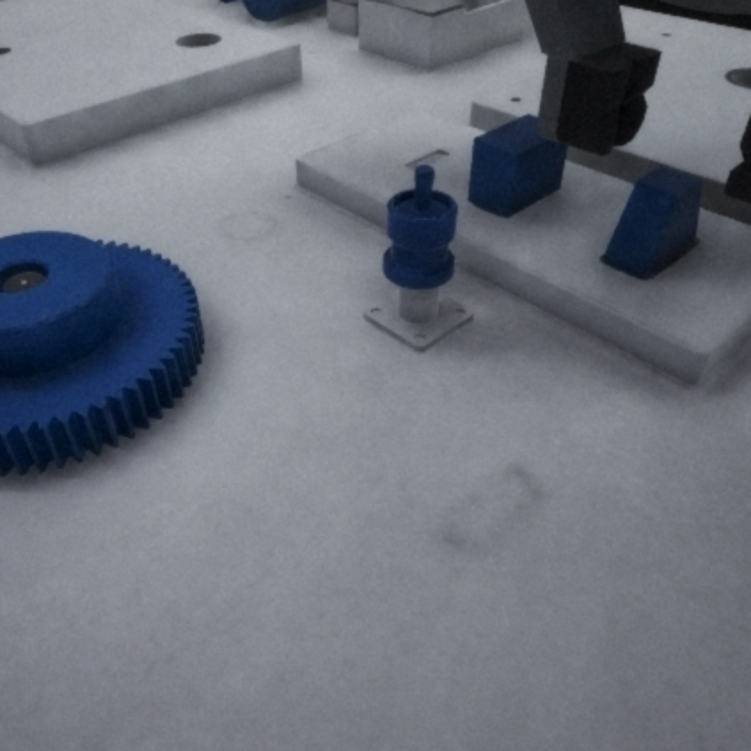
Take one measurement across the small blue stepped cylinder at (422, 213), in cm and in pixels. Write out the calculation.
Real span ≈ 2.3 cm
Edges: (416, 289), (427, 165)
Span in the image = sqrt((427 - 416)^2 + (289 - 165)^2) = 124 px
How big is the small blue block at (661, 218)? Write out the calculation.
Real span ≈ 2.3 cm
Edges: (635, 276), (682, 172)
Span in the image = sqrt((682 - 635)^2 + (276 - 172)^2) = 114 px
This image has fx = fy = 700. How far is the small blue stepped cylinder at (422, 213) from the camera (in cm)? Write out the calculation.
Distance = focal length * real span / span in the image = 700 * 2.3 / 124 = 13.0 cm
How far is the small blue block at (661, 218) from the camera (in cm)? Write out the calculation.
Distance = focal length * real span / span in the image = 700 * 2.3 / 114 = 14.1 cm
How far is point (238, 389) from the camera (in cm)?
13.5
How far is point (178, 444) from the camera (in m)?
0.125
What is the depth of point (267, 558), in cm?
10.7
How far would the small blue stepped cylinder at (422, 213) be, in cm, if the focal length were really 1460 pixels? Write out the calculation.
Distance = focal length * real span / span in the image = 1460 * 2.3 / 124 = 27.1 cm
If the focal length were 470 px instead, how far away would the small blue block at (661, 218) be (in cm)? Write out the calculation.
Distance = focal length * real span / span in the image = 470 * 2.3 / 114 = 9.5 cm
